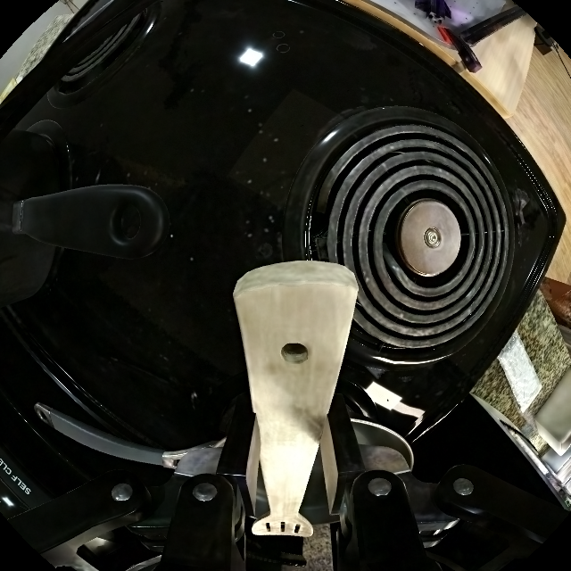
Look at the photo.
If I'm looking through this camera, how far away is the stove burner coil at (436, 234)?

0.174m

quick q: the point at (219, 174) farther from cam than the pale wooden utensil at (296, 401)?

yes

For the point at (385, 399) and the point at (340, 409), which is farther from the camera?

the point at (385, 399)

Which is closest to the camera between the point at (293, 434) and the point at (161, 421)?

the point at (293, 434)

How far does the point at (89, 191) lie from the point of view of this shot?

0.083m

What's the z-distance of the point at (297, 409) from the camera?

0.068m

